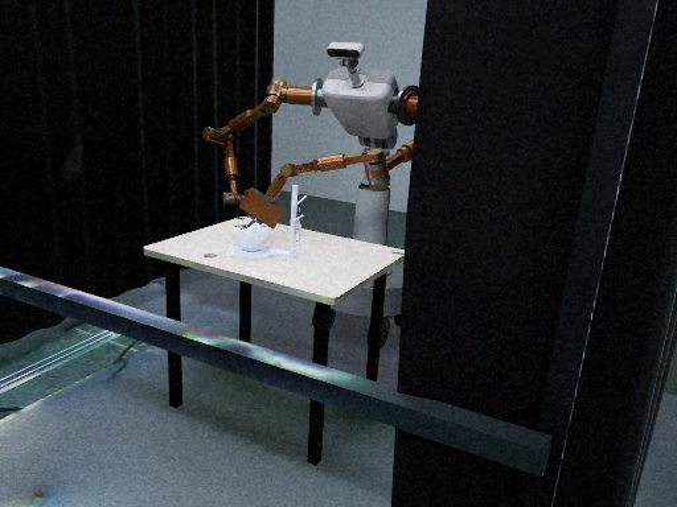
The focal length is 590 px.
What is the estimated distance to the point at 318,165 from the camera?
7.254 ft

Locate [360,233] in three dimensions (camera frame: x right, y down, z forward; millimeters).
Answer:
(105, -99, 2861)

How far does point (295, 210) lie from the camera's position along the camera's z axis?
81.25 inches

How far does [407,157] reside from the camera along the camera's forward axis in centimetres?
222.2

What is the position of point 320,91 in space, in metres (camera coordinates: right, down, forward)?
(-0.079, -0.719, 2.628)

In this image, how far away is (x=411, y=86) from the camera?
2434 millimetres

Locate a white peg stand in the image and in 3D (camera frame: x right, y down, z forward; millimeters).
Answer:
(265, 252), at (-260, -2, 2099)

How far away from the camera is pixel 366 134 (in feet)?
8.703

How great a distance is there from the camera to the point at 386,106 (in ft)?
8.055

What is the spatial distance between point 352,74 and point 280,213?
67.7 centimetres

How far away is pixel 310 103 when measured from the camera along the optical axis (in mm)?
2663

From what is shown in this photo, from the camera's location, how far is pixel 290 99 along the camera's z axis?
2.668 metres

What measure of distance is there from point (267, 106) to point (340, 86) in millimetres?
363

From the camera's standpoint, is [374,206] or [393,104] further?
[374,206]

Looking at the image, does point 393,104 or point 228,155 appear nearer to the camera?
point 393,104

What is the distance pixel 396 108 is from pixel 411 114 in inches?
2.78

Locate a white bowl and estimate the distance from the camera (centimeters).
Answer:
(257, 233), 205.9 centimeters

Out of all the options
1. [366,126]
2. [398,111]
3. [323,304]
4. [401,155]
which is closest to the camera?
[323,304]

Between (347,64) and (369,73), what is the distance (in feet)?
0.458
